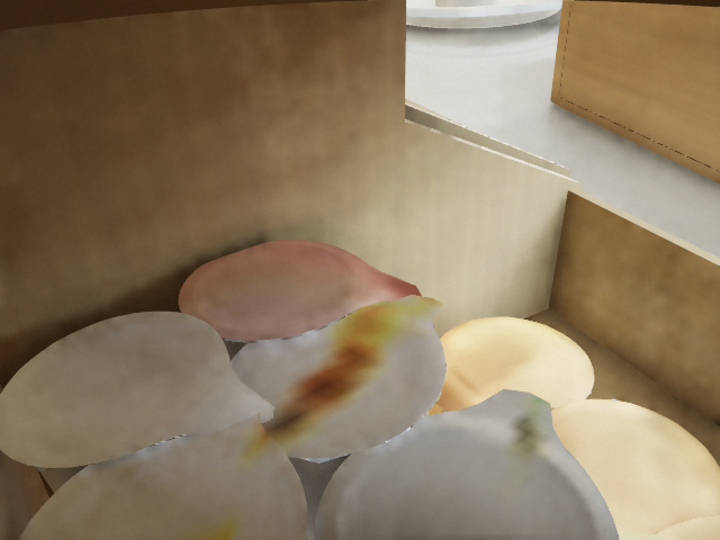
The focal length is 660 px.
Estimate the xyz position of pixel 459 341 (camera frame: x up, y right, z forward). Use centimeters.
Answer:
(-1.7, 2.3, 15.4)

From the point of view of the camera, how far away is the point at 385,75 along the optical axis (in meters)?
0.138

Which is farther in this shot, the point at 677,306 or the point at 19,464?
the point at 677,306

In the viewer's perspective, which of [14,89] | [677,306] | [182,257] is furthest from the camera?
[677,306]

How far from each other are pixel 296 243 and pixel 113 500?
66 millimetres

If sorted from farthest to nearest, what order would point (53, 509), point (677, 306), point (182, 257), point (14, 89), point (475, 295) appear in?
point (475, 295)
point (677, 306)
point (182, 257)
point (14, 89)
point (53, 509)

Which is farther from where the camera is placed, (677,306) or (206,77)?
(677,306)

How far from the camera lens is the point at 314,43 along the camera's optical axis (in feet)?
0.417

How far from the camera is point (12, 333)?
0.124 meters

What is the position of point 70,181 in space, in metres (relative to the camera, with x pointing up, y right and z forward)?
(0.016, -0.051, 0.117)

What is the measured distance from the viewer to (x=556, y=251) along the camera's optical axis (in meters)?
0.197

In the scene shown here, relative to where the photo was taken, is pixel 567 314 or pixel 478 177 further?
pixel 567 314

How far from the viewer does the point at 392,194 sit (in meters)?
0.154

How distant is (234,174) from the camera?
0.432ft

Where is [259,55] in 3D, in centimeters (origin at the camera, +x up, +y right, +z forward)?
(4.0, -1.9, 12.3)

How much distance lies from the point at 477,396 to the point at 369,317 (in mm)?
38

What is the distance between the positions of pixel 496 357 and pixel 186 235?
0.073 metres

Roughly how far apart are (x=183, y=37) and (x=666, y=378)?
0.145 meters

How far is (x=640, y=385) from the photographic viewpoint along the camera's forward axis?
178 millimetres

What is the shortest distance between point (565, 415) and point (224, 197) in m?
0.081

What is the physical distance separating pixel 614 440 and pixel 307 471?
6.6 cm

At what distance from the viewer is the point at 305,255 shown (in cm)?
13.3

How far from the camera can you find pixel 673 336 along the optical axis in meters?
0.169
